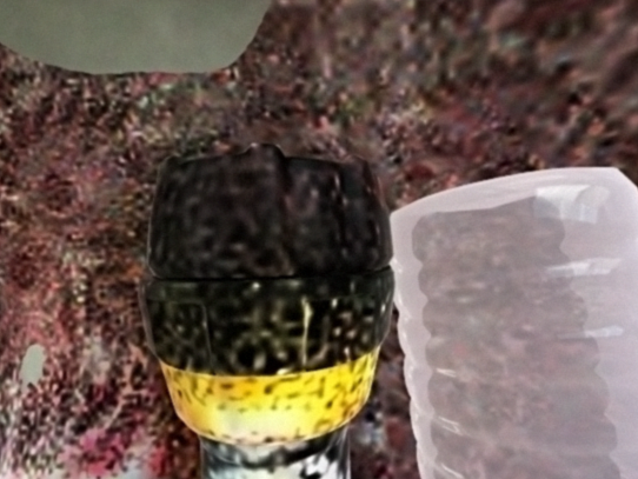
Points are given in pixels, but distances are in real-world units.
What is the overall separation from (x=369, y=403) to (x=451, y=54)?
0.127m

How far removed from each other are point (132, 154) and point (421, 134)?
102 millimetres

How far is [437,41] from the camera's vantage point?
11.5 centimetres

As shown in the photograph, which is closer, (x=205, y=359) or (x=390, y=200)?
(x=205, y=359)

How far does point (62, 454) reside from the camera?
3.78 inches

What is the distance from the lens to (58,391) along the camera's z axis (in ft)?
0.332

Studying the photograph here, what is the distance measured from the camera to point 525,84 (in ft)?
0.353

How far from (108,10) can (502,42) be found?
128 mm

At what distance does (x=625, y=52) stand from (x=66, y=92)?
0.169 meters

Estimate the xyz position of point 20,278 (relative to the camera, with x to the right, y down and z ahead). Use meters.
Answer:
(-0.104, 0.014, 0.105)

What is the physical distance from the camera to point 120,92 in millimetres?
101

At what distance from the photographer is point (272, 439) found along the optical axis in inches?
2.48

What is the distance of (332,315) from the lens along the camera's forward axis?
0.063 meters

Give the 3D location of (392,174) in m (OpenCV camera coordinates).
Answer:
(0.027, -0.024, 0.122)

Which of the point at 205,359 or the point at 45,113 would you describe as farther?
the point at 45,113

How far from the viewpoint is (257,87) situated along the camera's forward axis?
0.112m
